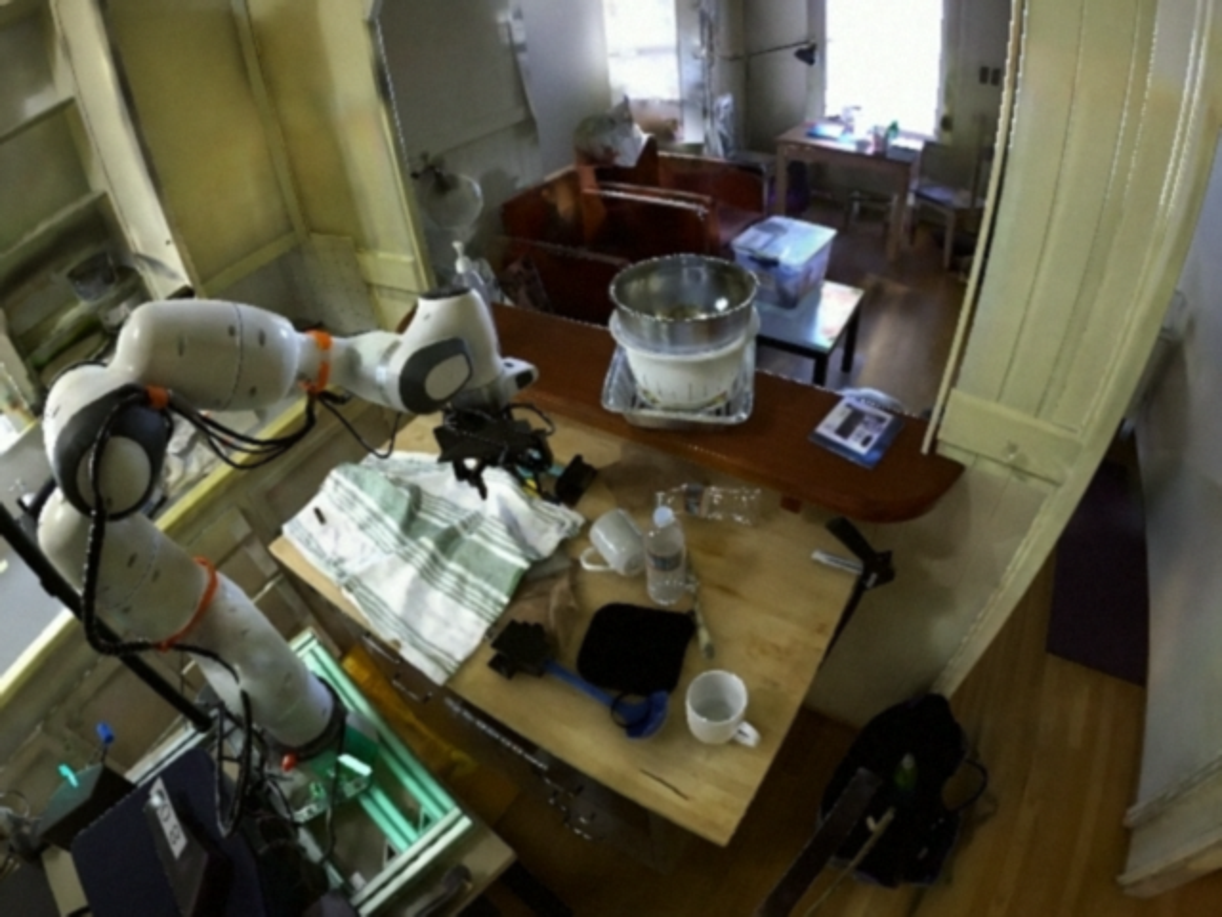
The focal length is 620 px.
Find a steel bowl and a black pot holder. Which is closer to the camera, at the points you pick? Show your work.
Steel bowl: pixel (678, 291), depth ≈ 116.3 cm
Black pot holder: pixel (653, 650), depth ≈ 94.9 cm
Depths: 94.9 < 116.3
Closer to the camera: black pot holder
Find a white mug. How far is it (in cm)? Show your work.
Position in the image: (621, 535)
Opposite edges: (611, 570), (621, 510)
Size in pixels = √((621 - 611)² + (570 - 510)²) = 61 px
True size ≈ 10.7 cm
Distance = focal length × true size / size in pixels = 620 × 10.7 / 61 = 108.8 cm
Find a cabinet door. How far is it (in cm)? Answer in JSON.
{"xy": [117, 136], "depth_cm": 86.9}
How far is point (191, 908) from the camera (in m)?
0.528
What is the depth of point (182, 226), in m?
1.289
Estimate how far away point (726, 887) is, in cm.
137.9
